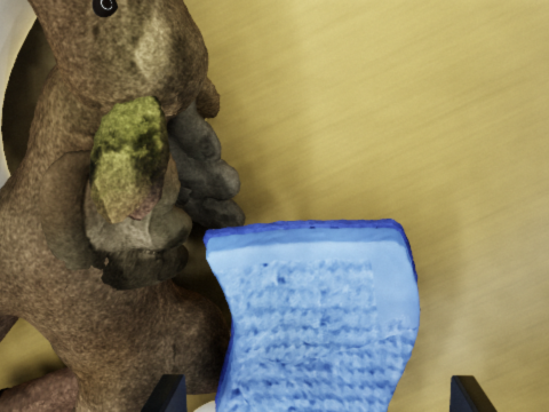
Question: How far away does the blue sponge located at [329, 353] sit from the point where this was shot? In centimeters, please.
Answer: 15.4 centimeters

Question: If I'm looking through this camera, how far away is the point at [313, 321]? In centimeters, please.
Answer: 14.9 centimeters

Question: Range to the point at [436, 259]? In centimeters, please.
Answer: 20.0 centimeters

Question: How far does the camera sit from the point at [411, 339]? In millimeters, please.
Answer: 147 millimeters

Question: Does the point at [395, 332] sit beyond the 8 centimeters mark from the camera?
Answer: Yes

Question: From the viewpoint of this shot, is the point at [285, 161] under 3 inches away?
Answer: No

